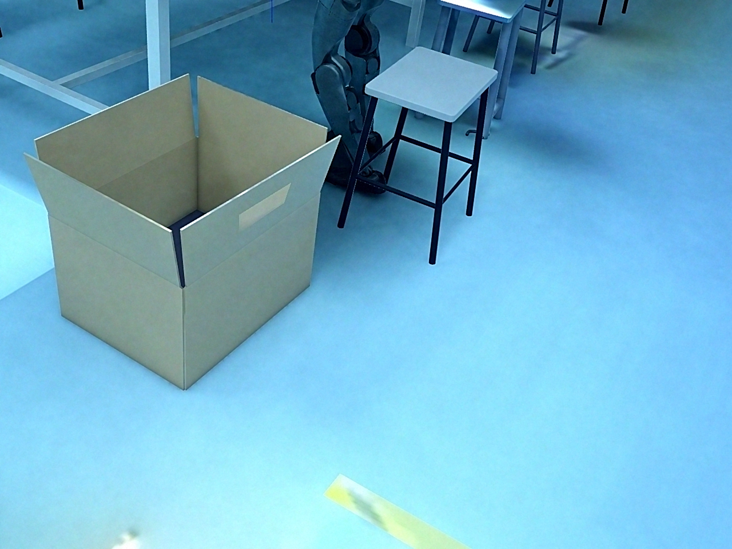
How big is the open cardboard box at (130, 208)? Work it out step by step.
Actual size ≈ 70.7 cm
Endpoints: (28, 167), (310, 281)
Size in pixels = √((310 − 28)² + (281 − 167)²) = 304 px
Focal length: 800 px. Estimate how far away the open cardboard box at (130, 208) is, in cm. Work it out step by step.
Depth = focal length × actual size ÷ size in pixels = 800 × 70.7 ÷ 304 = 186.1 cm
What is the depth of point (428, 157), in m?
2.632
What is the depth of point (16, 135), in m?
2.402
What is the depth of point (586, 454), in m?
1.699
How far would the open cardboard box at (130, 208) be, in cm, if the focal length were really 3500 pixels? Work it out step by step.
Depth = focal length × actual size ÷ size in pixels = 3500 × 70.7 ÷ 304 = 814.0 cm
